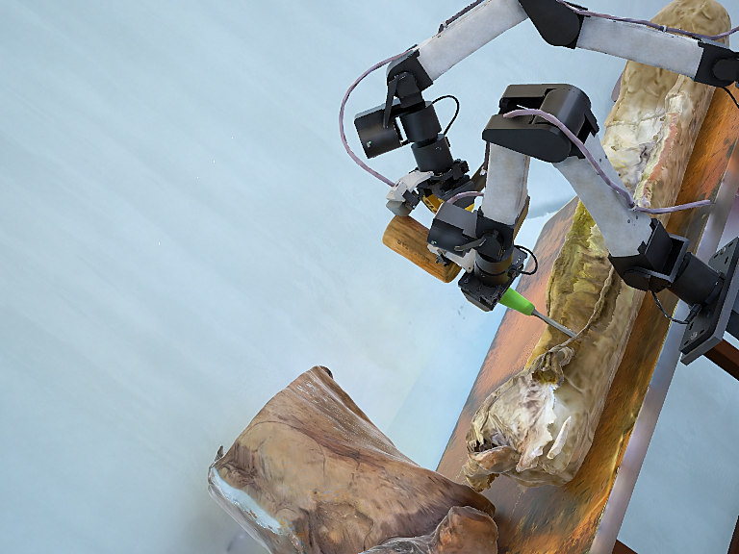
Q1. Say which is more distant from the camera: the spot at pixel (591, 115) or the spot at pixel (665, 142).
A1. The spot at pixel (665, 142)

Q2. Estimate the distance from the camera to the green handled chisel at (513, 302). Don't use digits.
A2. Two hundred ninety-six centimetres

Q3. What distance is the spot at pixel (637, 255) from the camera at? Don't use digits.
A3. Two hundred sixty-six centimetres

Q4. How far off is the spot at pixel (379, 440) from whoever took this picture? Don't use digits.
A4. Three hundred centimetres

